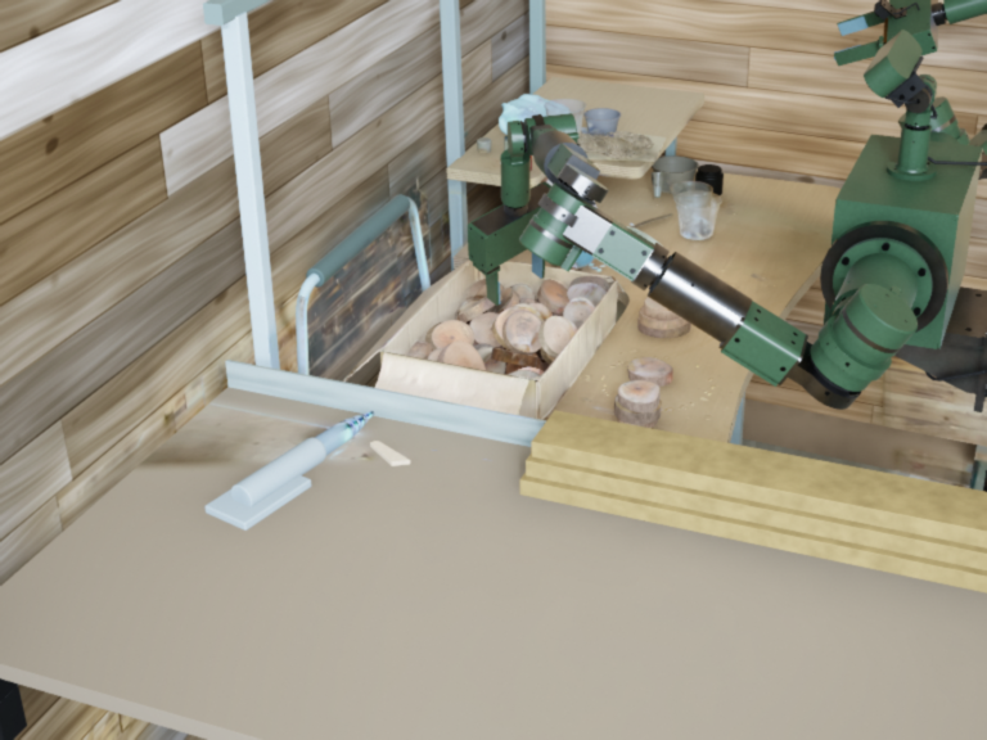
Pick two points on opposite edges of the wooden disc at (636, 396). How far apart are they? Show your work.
Actual span ≈ 6.1 cm
Edges: (618, 396), (660, 396)
Span in pixels = 660 − 618 = 42 px
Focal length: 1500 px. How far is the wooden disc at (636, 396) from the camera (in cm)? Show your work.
Distance from the camera = focal length × actual span ÷ span in pixels = 1500 × 6.1 ÷ 42 = 217.9 cm
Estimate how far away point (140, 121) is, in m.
1.97
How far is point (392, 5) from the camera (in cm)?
259.6
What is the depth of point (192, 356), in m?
2.18
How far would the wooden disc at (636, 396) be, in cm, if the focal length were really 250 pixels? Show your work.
Distance from the camera = focal length × actual span ÷ span in pixels = 250 × 6.1 ÷ 42 = 36.3 cm
